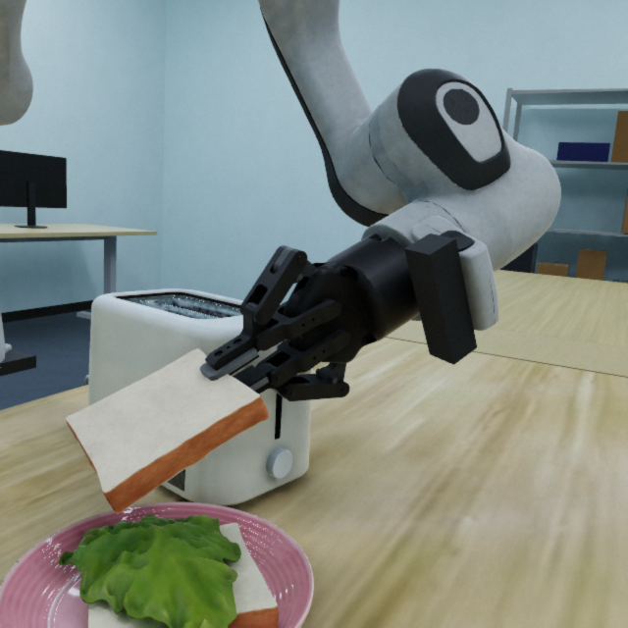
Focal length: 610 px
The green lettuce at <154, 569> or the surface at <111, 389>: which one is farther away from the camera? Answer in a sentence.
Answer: The surface at <111, 389>, it's more distant.
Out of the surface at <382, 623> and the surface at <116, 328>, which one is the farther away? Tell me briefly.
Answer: The surface at <116, 328>, by depth.
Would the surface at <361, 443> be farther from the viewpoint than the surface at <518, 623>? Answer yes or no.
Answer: yes
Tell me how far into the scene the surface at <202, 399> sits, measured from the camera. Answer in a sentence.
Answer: It's about 393 millimeters away.
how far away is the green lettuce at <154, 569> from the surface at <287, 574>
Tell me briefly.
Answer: Looks like 95 millimeters.
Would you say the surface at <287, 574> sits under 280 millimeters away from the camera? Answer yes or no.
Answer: no
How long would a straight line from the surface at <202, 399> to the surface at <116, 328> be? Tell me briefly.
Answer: Around 216 millimeters, point to point.
